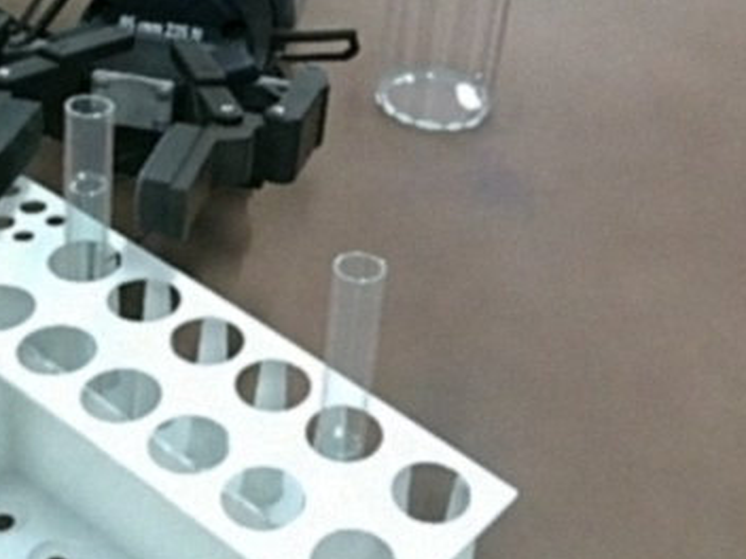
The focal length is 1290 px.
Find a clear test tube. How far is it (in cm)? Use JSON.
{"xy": [92, 238], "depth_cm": 42.3}
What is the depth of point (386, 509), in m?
0.361
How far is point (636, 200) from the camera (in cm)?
70.3
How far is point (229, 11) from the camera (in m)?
0.531
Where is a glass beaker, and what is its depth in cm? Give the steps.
Pixel: (427, 22)
Edge pixels: (383, 20), (506, 31)
Size in the image = sqrt((506 - 383)**2 + (31 - 20)**2) = 123 px
Physical size ~ 6.8 cm
Distance from the camera = focal length * physical size / size in the image = 1290 * 6.8 / 123 = 71.3 cm
